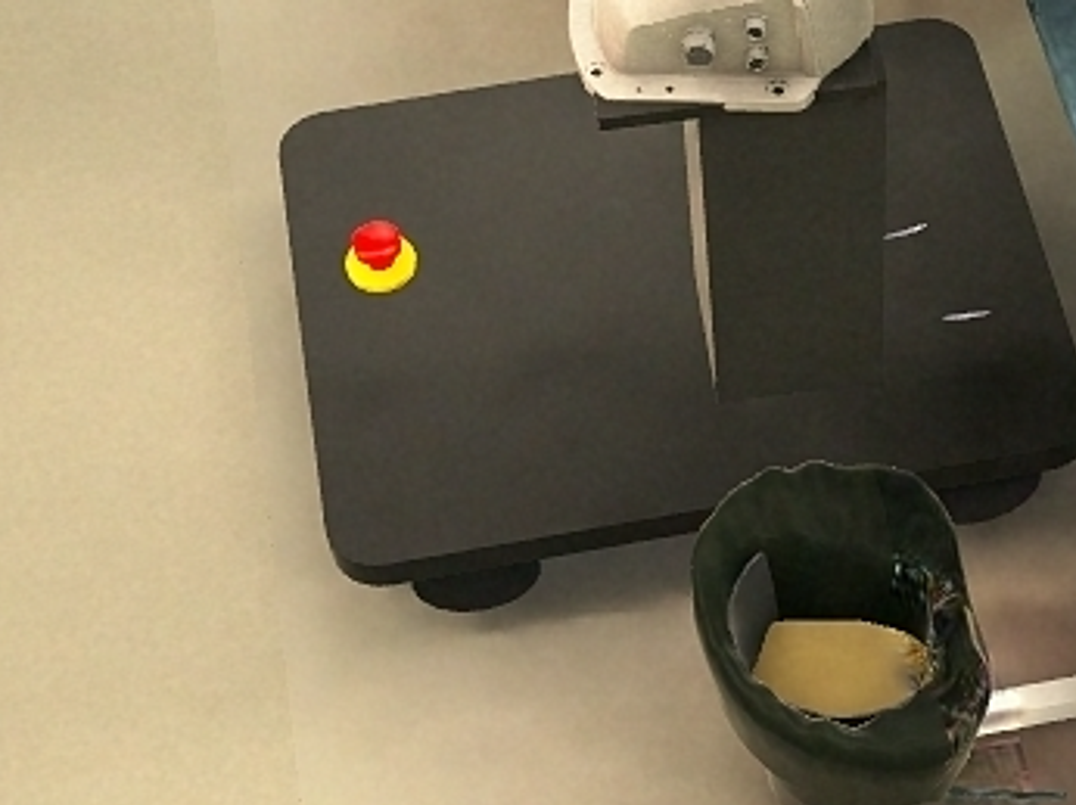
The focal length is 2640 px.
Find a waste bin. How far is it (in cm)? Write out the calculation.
Pixel: (894, 694)
Endpoints: (712, 678), (973, 606)
Size in the image = √((973 − 712)² + (678 − 606)²) = 271 px
Physical size ≈ 22.1 cm
Depth = focal length × physical size / size in the image = 2640 × 22.1 / 271 = 215.3 cm
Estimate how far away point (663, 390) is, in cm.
246.4
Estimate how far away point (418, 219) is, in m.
2.582
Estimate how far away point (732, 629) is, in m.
2.186
